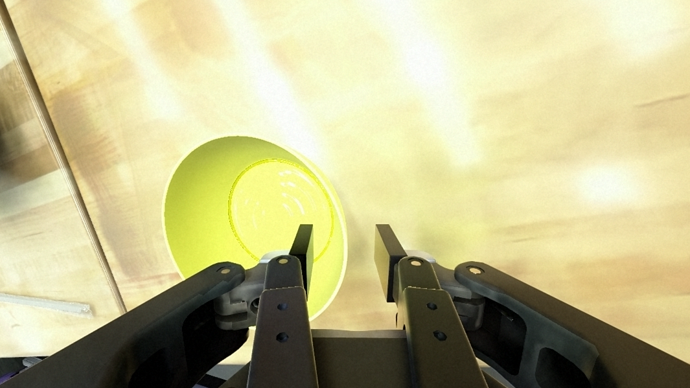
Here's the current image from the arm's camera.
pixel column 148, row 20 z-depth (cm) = 17.2
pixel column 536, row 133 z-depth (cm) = 14.1
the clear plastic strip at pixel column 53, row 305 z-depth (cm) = 26.8
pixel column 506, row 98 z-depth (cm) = 14.0
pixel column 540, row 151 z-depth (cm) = 14.3
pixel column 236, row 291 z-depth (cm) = 8.1
